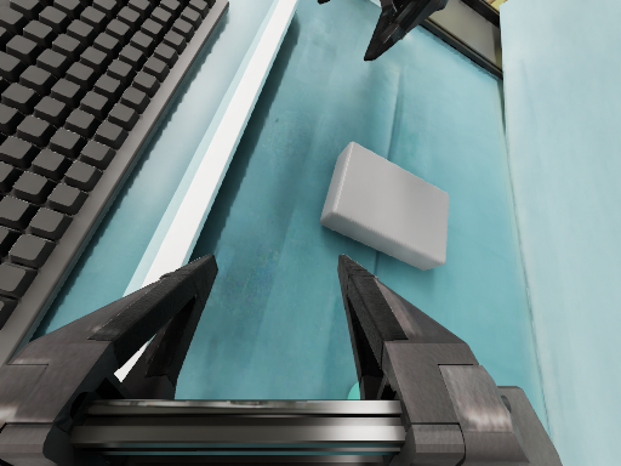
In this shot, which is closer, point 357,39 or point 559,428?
point 559,428

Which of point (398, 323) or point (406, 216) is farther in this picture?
point (406, 216)

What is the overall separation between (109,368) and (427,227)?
27.6 centimetres

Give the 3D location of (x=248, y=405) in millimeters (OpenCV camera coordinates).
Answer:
(-17, 46, 77)

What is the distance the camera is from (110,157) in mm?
212

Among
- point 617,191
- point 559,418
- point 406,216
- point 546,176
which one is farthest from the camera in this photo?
point 546,176

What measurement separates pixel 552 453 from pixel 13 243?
0.264m

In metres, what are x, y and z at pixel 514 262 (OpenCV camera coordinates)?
(0.267, 0.039, 0.379)

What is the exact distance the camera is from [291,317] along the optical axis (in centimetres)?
24.2

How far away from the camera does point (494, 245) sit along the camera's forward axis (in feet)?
1.228

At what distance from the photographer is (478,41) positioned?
55.4 cm

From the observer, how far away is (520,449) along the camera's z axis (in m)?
0.064

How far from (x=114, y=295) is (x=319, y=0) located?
268mm

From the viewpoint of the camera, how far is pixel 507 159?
454 mm

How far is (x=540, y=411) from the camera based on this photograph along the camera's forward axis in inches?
12.35

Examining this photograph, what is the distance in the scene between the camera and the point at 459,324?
1.015 ft

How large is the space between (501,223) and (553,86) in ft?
0.784
